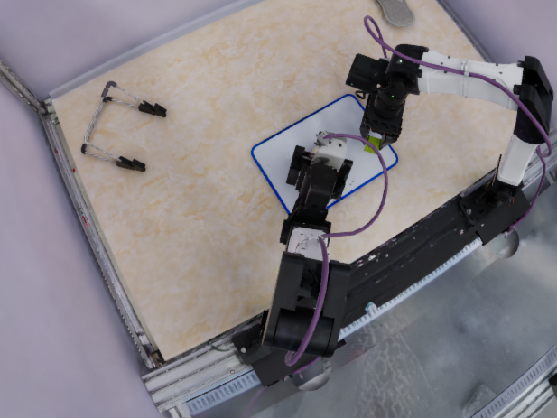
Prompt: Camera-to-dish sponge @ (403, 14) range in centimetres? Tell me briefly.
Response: 111.1 centimeters from the camera.

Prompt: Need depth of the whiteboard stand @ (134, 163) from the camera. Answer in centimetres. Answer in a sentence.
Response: It's about 94.8 centimeters away.

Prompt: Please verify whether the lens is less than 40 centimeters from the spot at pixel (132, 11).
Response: No.

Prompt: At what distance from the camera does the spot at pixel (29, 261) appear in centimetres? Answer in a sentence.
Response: I'd estimate 62.4 centimeters.

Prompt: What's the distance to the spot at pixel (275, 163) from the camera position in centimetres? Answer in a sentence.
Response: I'd estimate 100.9 centimeters.

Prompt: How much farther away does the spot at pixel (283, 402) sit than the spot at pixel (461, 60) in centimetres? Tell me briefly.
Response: Approximately 22.9 centimeters.

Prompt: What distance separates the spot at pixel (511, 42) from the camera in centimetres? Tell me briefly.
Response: Looks like 106.1 centimeters.

